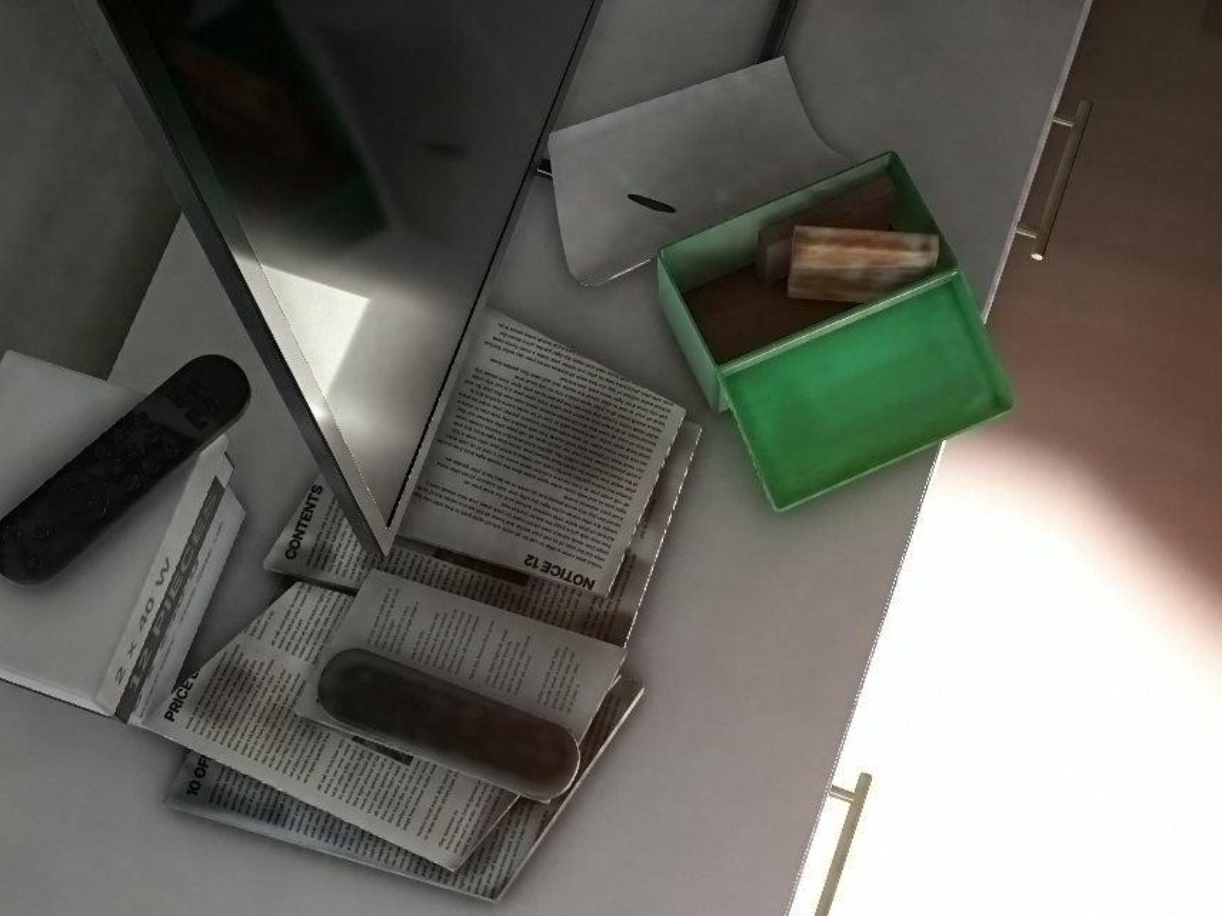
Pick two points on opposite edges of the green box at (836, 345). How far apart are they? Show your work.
True size ≈ 15.4 cm
Edge pixels: (773, 200), (888, 464)
Size in the image = √((888 - 773)² + (464 - 200)²) = 288 px
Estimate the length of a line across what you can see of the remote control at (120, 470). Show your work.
True size ≈ 3.9 cm
Edge pixels: (94, 440), (145, 500)
Size in the image = √((145 - 94)² + (500 - 440)²) = 79 px
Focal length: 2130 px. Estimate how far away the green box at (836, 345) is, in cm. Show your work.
Depth = focal length · true size / size in the image = 2130 · 15.4 / 288 = 113.9 cm
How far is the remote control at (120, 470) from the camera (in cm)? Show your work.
Depth = focal length · true size / size in the image = 2130 · 3.9 / 79 = 105.2 cm
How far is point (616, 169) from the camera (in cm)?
118.5
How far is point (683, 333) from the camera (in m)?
1.15
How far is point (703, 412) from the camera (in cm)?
116.3
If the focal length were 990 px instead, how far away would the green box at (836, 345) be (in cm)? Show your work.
Depth = focal length · true size / size in the image = 990 · 15.4 / 288 = 52.9 cm
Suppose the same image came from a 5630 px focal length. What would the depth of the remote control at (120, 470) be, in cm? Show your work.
Depth = focal length · true size / size in the image = 5630 · 3.9 / 79 = 277.9 cm
